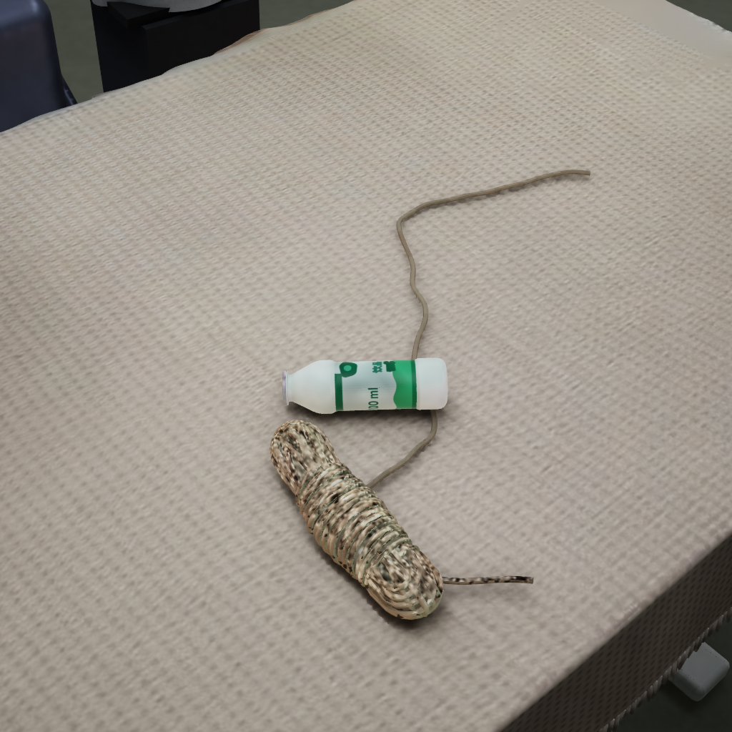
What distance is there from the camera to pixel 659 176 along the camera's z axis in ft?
3.345

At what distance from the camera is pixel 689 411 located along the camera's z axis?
80.7 cm

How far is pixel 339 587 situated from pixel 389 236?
13.83 inches

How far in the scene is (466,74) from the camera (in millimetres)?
1134

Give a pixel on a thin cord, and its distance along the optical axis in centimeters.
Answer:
[480, 194], 98.0 centimeters

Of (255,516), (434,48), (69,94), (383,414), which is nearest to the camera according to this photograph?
(255,516)

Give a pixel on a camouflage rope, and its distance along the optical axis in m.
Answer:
(337, 528), 0.675 m

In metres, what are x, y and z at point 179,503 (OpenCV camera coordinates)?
(-0.122, 0.090, 0.732)

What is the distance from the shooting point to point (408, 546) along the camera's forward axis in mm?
668

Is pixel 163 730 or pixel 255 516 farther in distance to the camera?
pixel 255 516

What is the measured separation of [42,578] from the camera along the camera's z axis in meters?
0.687

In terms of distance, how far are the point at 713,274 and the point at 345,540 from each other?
0.427 m

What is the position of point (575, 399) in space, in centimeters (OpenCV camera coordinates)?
(15.2, 2.4, 81.1)

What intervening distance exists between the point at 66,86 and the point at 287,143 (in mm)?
394

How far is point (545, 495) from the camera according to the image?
29.36 inches

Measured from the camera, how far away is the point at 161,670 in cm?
64.5

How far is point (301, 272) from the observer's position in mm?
901

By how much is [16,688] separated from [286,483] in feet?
0.662

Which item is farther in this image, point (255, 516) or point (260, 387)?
point (260, 387)
